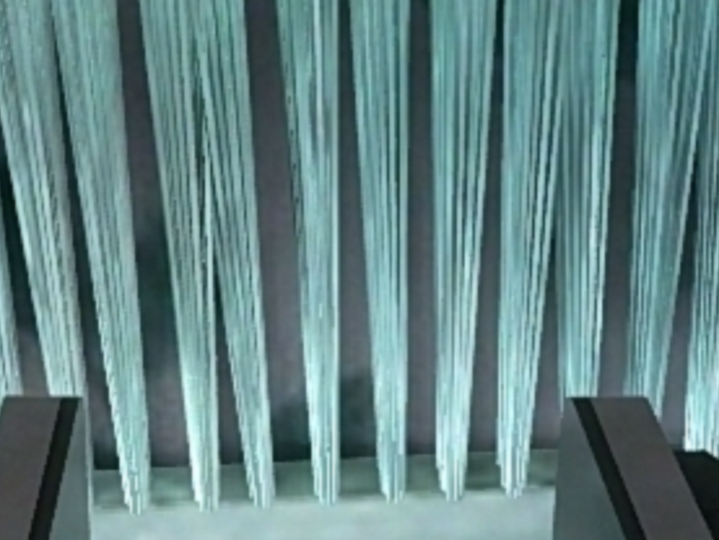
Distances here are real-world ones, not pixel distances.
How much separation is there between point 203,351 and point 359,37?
37 mm

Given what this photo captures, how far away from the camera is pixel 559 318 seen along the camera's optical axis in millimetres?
210

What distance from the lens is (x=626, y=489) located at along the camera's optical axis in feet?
0.52

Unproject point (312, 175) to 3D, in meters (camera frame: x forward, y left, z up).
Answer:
(0.196, 0.005, 0.009)

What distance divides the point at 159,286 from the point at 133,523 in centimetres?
2.6

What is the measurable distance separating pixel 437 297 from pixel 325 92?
1.00 inches

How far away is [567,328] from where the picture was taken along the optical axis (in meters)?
0.21

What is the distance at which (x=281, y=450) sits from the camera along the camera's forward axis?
0.721 ft

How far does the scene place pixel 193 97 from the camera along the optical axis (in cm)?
19.2

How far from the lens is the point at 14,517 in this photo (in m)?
0.15

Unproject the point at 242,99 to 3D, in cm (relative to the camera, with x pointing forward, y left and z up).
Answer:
(19.1, 1.1, 1.6)

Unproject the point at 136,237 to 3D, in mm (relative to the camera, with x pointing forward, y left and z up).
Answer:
(206, 23, 3)

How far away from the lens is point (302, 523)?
215 mm

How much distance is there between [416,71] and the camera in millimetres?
199

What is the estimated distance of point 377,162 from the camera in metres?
0.20
